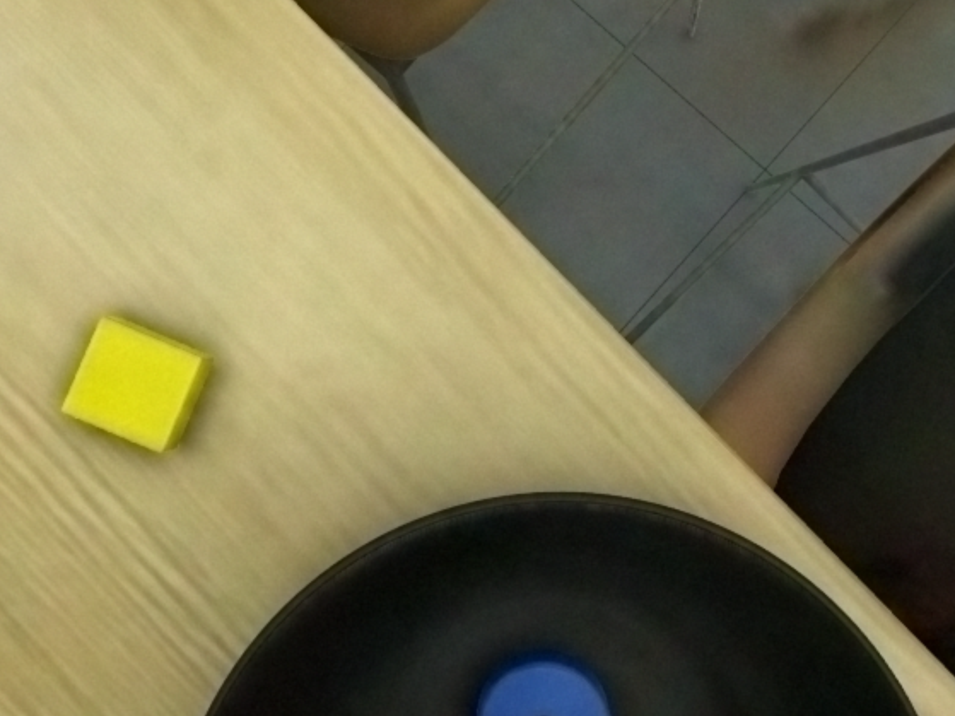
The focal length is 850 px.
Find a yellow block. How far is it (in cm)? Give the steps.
Position in the image: (154, 410)
Edges: (82, 360), (192, 407)
Apparent size = √((192 - 82)² + (407 - 360)²) = 120 px
Physical size ≈ 3.3 cm
Distance = focal length × physical size / apparent size = 850 × 3.3 / 120 = 23.4 cm
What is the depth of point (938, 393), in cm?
42.3
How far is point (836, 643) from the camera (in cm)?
19.6
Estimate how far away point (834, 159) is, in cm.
92.1
